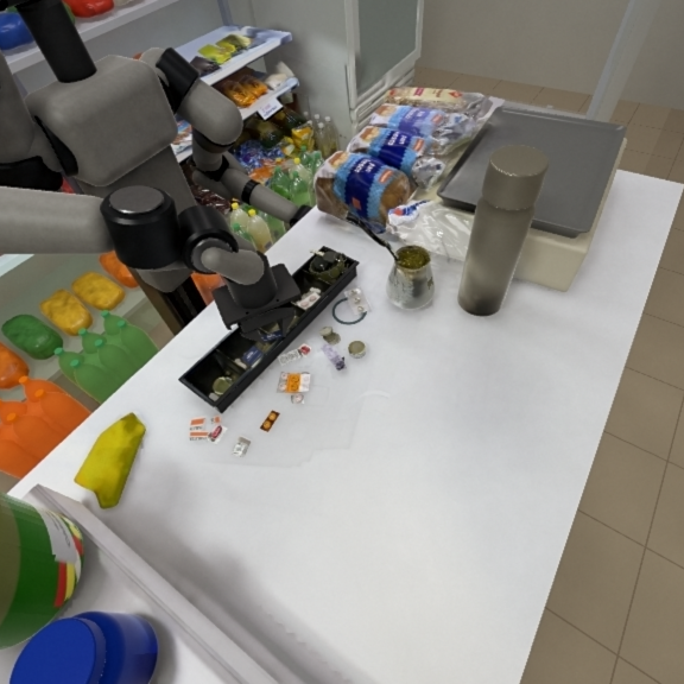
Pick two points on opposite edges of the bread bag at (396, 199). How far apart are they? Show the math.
Physical size ~ 11.4 cm
Edge pixels: (382, 234), (406, 175)
Apparent size = sqrt((406 - 382)**2 + (234 - 175)**2) = 64 px
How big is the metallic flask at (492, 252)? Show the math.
Physical size ~ 25.3 cm
Edge pixels: (474, 315), (523, 146)
Apparent size = sqrt((523 - 474)**2 + (315 - 146)**2) = 176 px
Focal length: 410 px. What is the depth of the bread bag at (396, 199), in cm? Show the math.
Distance from the camera = focal length * physical size / apparent size = 410 * 11.4 / 64 = 73.0 cm
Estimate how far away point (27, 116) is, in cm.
58.2
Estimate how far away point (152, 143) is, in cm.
70.3
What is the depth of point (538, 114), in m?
0.801
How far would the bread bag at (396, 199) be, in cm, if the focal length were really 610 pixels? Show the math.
Distance from the camera = focal length * physical size / apparent size = 610 * 11.4 / 64 = 108.7 cm
